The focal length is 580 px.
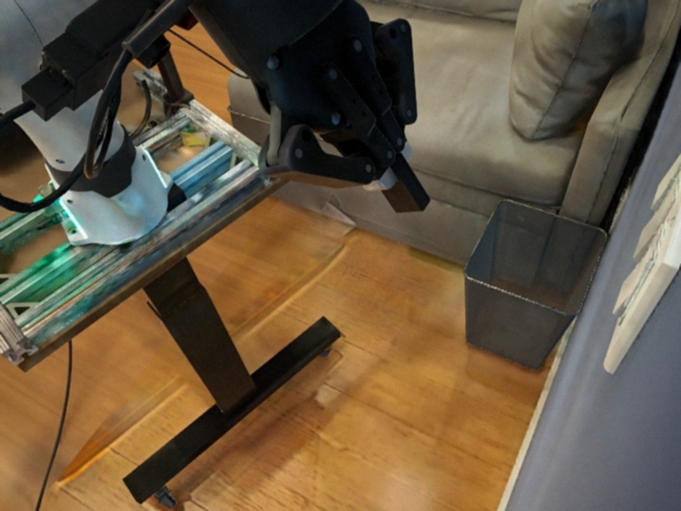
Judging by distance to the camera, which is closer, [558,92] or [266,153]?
[266,153]

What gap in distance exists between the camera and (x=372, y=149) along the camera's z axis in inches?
12.38

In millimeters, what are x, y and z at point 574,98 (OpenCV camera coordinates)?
(527, -355, 1310)

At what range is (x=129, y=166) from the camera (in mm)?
824

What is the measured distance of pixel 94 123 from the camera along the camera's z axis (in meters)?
0.248

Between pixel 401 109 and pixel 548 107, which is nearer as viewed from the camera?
pixel 401 109

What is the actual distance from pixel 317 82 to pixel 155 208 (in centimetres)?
66.7

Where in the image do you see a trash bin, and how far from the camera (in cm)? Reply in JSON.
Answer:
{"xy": [544, 295], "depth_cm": 159.8}

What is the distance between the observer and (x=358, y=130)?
0.306 meters

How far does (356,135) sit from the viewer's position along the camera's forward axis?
1.019 feet

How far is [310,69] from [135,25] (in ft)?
0.309

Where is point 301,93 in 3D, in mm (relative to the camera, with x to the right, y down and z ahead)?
(-19, -79, 283)

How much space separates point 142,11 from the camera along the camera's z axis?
29.9 centimetres

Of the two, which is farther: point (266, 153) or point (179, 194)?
point (179, 194)

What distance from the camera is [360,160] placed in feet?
1.005

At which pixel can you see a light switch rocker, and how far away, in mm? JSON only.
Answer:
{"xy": [647, 235], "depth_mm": 359}

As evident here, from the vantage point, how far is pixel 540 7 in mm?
1306

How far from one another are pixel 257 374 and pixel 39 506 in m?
0.623

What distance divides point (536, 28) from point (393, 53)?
3.679 feet
